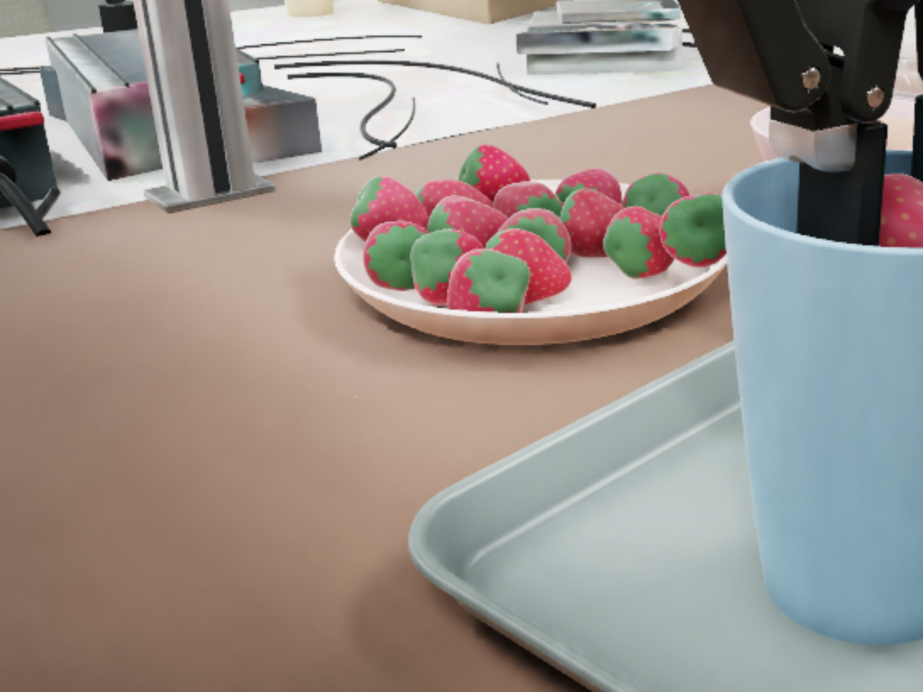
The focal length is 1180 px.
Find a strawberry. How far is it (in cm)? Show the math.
Position in the image: (646, 256)
Edges: (625, 208), (645, 277)
Size in the image = √((645 - 625)² + (277 - 208)²) = 72 px
Actual size ≈ 3.3 cm
Depth = focal length × actual size / size in the image = 1180 × 3.3 / 72 = 54.1 cm
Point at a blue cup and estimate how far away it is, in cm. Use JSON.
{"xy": [862, 510], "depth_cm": 28.2}
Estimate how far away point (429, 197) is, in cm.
57.2
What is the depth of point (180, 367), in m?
0.47
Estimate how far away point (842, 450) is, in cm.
27.6
